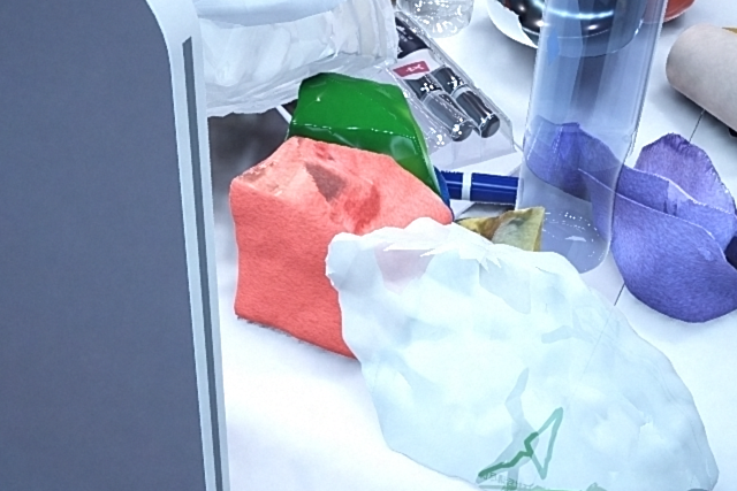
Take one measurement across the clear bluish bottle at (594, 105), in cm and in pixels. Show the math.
Physical span ≈ 6.2 cm
Edge pixels: (531, 91), (641, 116)
Span in the image = √((641 − 531)² + (116 − 91)²) = 113 px
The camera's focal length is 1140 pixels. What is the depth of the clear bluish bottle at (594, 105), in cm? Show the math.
Distance = focal length × physical span ÷ span in the image = 1140 × 6.2 ÷ 113 = 62.5 cm
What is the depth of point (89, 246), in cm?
39.4
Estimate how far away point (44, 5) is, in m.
0.336
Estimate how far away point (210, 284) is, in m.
0.394
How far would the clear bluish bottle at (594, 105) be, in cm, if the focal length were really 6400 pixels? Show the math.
Distance = focal length × physical span ÷ span in the image = 6400 × 6.2 ÷ 113 = 351.2 cm
